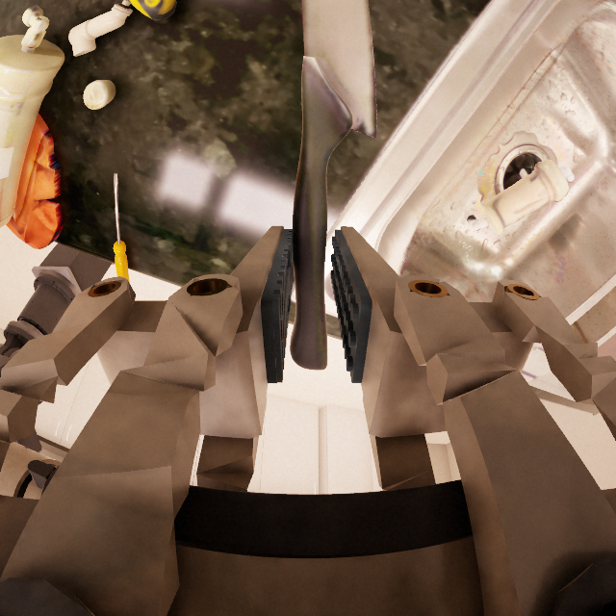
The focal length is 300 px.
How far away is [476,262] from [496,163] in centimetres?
18.0

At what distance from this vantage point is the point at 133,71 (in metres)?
0.14

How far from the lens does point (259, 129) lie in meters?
0.18

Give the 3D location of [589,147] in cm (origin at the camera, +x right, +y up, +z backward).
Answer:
(43.8, 24.9, -27.3)

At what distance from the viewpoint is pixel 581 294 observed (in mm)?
307

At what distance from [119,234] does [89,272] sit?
53.3 centimetres

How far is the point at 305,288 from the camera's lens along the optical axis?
109mm

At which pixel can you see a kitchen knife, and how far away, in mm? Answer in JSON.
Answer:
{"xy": [329, 102], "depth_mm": 63}

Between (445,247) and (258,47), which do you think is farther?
(445,247)

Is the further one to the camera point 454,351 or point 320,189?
point 320,189

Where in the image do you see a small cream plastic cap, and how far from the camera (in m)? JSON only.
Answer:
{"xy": [96, 98], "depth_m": 0.132}

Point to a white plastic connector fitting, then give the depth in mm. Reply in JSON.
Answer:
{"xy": [91, 45], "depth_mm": 107}

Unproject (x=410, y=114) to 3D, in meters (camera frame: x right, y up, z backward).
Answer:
(0.069, 0.130, -0.165)

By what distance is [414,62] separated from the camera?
139 millimetres

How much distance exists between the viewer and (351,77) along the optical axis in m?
0.06

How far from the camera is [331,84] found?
64 mm

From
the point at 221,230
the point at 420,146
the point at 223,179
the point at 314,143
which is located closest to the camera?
the point at 314,143

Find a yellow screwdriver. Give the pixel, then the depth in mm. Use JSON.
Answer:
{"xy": [121, 254], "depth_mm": 242}

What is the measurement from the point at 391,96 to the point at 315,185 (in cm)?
14.0

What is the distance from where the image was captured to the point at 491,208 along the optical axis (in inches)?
13.46

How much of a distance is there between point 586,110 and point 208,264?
0.55 metres
